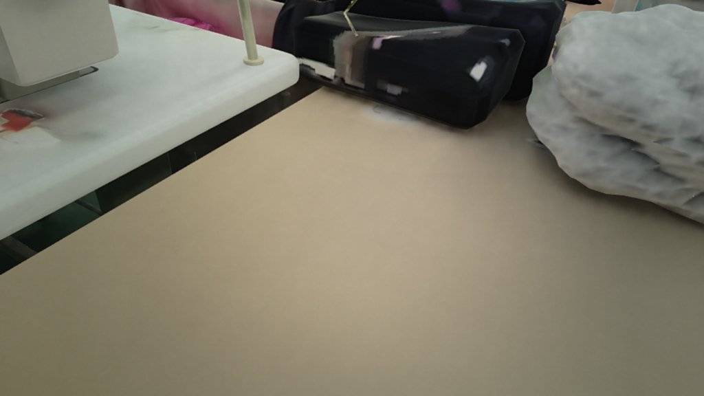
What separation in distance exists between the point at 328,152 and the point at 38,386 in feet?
1.325

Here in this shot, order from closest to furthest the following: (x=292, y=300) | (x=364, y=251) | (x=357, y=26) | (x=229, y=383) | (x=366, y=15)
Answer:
(x=229, y=383) < (x=292, y=300) < (x=364, y=251) < (x=357, y=26) < (x=366, y=15)

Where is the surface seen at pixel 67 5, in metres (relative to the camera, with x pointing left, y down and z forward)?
(0.311, -0.211, 0.524)

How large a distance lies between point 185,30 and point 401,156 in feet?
1.516

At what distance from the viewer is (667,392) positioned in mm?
376

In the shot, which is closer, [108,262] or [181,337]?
[181,337]

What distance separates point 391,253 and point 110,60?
1.686 feet

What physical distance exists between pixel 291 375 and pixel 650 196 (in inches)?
17.39

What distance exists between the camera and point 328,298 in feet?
1.420

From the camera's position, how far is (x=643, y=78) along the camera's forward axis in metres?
0.515

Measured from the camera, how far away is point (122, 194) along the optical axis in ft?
2.238

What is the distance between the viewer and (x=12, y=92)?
0.576m

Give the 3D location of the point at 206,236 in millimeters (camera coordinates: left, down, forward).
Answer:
(149, 39, 491)

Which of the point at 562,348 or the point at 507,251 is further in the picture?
the point at 507,251

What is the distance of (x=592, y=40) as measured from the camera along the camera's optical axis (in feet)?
1.990

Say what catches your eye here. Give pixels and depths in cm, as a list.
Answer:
- thread stand (245, 16): 68.3 cm

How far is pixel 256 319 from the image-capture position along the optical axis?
40.9cm

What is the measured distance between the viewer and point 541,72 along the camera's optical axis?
716 mm
